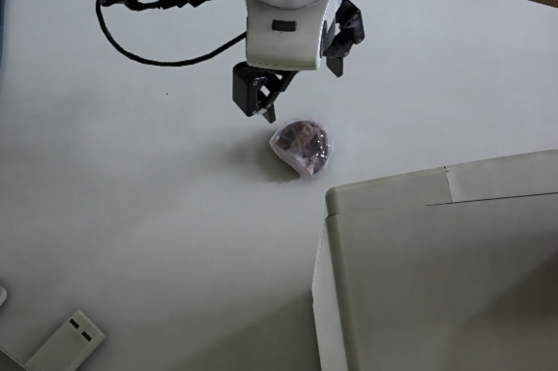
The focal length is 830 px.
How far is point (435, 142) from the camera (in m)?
0.998
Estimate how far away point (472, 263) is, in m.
0.621
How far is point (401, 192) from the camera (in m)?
0.651
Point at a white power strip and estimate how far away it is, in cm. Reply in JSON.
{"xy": [79, 340], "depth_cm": 89.3}
